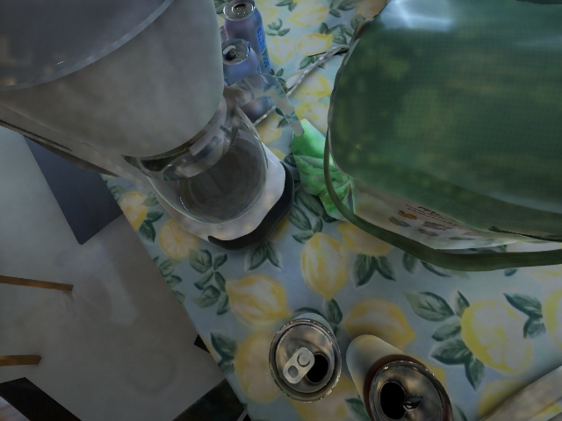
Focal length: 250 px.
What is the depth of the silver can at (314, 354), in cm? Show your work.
Physical span ≈ 5.6 cm
Edge pixels: (272, 376), (338, 343)
Span in pixels = √((338 - 272)² + (376 - 343)²) = 74 px
Depth = focal length × physical span / span in pixels = 250 × 5.6 / 74 = 18.9 cm
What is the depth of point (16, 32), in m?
0.115
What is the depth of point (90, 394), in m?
1.051
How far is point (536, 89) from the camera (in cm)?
14.8
